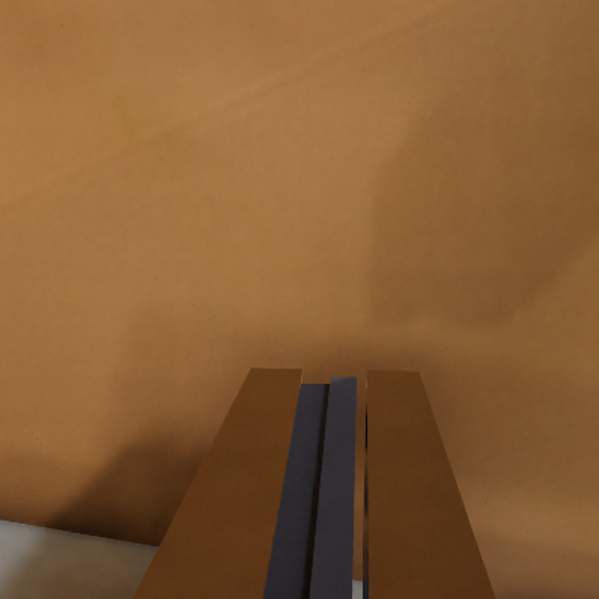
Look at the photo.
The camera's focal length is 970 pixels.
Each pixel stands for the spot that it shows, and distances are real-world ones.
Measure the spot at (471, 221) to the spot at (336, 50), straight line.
2.2 centimetres
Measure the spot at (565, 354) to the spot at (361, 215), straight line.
2.6 centimetres
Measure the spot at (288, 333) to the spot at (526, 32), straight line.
3.9 centimetres
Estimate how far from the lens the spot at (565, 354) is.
10.1 centimetres
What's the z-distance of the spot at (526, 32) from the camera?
9.4 centimetres
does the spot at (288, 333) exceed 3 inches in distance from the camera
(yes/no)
Yes
